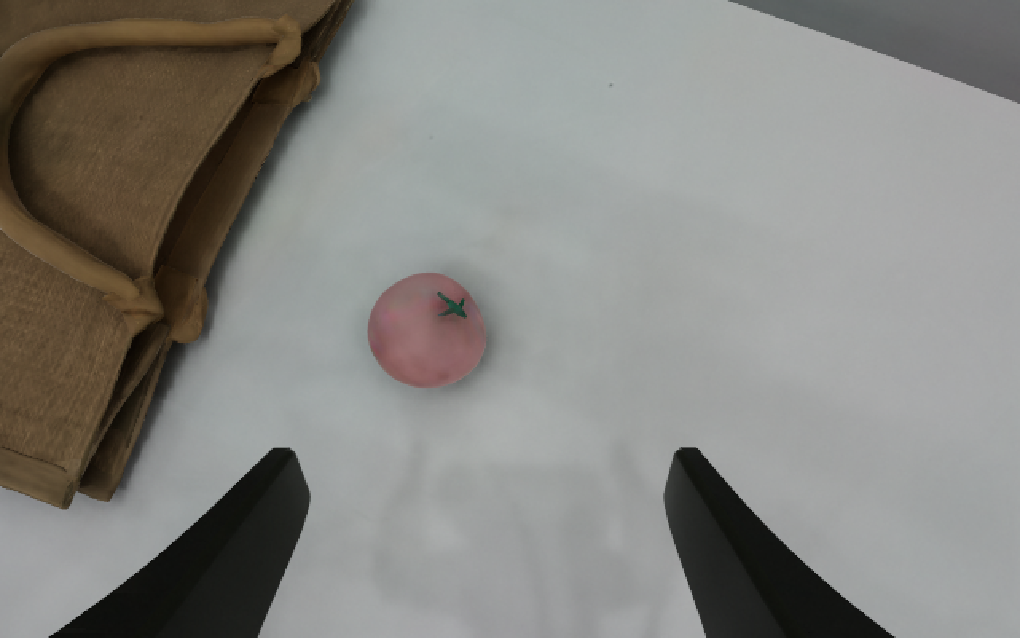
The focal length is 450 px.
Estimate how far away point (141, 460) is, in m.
0.256
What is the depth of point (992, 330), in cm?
27.3
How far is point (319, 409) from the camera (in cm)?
26.3
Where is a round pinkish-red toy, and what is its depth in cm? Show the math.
Pixel: (426, 316)
Opposite edges: (374, 357), (477, 306)
Span in the image = √((477 - 374)² + (357 - 306)²) = 115 px
Physical span ≈ 6.0 cm
Depth = focal length · physical span / span in the image = 450 · 6.0 / 115 = 23.5 cm
